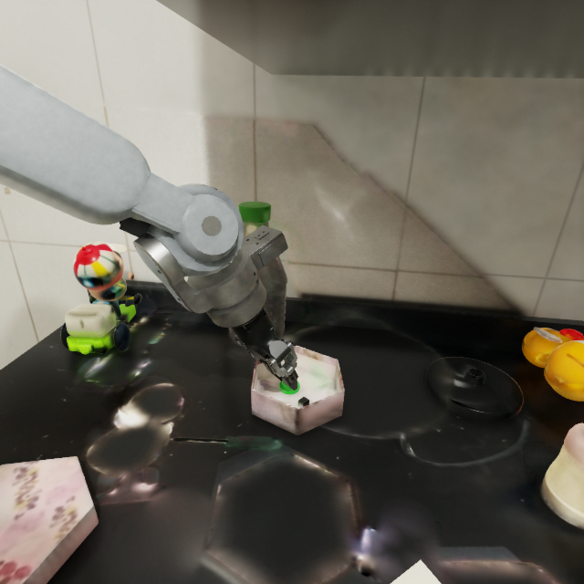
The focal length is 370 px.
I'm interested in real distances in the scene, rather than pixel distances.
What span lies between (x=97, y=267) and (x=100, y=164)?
1.255 feet

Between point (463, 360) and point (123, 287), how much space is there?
619 mm

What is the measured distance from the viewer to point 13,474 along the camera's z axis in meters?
0.412

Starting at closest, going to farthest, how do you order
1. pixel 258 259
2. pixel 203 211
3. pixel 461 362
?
pixel 203 211
pixel 258 259
pixel 461 362

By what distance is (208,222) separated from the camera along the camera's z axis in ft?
1.137

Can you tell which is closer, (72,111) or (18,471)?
(72,111)

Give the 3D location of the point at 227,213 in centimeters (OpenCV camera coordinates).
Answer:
(-6.1, -7.5, 35.7)

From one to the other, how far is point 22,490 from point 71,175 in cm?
33.7

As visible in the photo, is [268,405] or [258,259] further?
[268,405]

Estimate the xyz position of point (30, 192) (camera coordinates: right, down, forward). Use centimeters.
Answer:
(-21.3, -8.1, 30.5)

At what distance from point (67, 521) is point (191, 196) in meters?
0.337

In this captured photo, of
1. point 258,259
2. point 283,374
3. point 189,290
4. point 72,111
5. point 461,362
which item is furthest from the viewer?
point 461,362

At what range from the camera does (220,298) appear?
1.336 feet

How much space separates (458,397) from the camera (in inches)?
22.12

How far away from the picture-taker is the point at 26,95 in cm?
27.0

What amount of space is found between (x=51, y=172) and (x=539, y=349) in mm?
720

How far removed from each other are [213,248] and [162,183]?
0.232 ft

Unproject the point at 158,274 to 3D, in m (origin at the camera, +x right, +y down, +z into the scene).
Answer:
(-0.130, -0.017, 0.365)

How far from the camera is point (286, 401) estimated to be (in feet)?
1.848

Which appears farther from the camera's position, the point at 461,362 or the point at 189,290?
the point at 461,362

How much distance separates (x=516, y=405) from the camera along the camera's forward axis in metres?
0.550

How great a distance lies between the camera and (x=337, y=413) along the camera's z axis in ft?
1.758

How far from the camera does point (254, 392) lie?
0.522 metres
